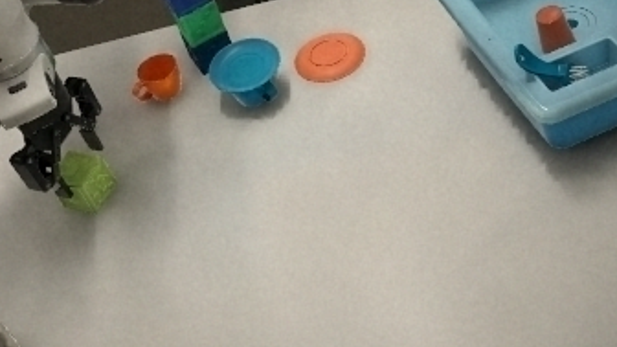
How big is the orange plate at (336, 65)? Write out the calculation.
Physical size ≈ 9.3 cm
Opposite edges: (295, 57), (363, 57)
Size in pixels = 363 - 295 = 68 px
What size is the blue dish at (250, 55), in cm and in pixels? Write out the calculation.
Physical size ≈ 9.6 cm
Opposite edges: (209, 66), (279, 66)
Size in pixels = 279 - 209 = 70 px
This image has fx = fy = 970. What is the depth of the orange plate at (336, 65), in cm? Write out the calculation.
Distance from the camera = focal length * physical size / size in pixels = 970 * 9.3 / 68 = 132.7 cm
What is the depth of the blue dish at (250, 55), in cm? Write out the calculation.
Distance from the camera = focal length * physical size / size in pixels = 970 * 9.6 / 70 = 133.0 cm
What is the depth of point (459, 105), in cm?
117.8
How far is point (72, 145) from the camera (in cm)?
133.5
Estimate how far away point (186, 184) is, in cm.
121.6
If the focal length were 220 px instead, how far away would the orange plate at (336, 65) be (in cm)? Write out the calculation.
Distance from the camera = focal length * physical size / size in pixels = 220 * 9.3 / 68 = 30.1 cm
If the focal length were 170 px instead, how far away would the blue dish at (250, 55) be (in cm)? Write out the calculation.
Distance from the camera = focal length * physical size / size in pixels = 170 * 9.6 / 70 = 23.3 cm
